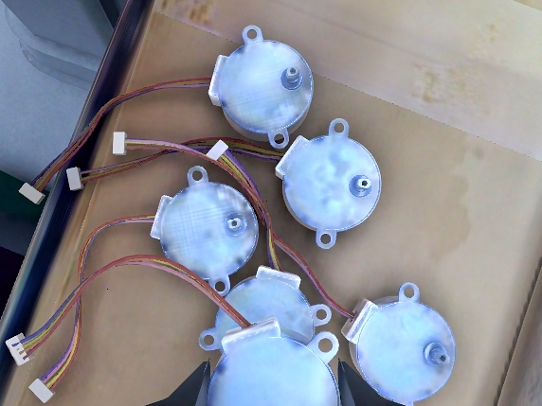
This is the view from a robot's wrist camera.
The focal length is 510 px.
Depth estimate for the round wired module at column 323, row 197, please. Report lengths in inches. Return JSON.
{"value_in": 7.6}

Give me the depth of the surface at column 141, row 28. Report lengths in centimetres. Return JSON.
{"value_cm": 21.6}

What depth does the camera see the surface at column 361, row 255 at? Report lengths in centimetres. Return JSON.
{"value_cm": 20.8}

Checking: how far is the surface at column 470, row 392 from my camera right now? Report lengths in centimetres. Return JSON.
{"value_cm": 20.4}

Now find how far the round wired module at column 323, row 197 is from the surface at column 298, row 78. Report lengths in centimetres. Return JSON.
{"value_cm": 4.6}

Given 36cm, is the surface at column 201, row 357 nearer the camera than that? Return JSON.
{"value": true}

